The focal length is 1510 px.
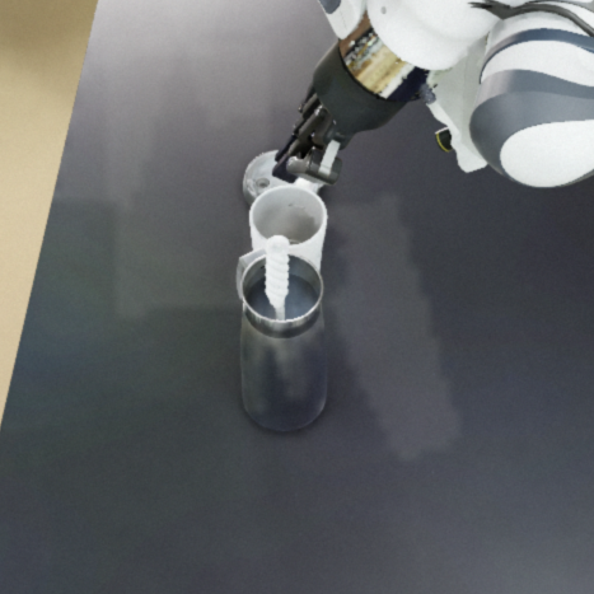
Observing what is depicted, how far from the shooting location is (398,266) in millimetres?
1791

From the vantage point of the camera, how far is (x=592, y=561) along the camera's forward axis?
160.0 centimetres

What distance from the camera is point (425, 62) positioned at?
1.112 meters

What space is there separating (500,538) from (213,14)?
80.9cm

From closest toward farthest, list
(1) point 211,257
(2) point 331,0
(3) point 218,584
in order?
1. (2) point 331,0
2. (3) point 218,584
3. (1) point 211,257

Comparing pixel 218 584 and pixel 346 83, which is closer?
pixel 346 83

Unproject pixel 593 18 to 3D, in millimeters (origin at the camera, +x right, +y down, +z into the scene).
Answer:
(212, -199, 1074)

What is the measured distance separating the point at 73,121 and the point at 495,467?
27.24 inches

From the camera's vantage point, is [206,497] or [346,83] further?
[206,497]

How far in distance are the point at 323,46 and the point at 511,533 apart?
70.4cm

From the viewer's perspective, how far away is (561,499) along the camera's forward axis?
163.6 cm

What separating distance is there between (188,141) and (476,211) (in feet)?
1.211

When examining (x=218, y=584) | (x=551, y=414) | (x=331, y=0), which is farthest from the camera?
(x=551, y=414)

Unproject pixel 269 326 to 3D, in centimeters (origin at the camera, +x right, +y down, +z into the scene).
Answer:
(-2.8, 2.9, 149.9)

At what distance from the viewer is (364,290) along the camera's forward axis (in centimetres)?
177.3

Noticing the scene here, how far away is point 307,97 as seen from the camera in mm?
1284

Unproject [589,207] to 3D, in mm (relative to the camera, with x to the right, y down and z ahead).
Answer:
(354, -108, 1834)

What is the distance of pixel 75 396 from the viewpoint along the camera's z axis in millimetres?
1701

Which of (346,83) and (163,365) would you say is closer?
(346,83)

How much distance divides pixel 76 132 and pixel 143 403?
0.398 m

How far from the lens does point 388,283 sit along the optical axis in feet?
5.835

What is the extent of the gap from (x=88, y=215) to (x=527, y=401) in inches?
22.41

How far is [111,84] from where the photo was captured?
1938mm
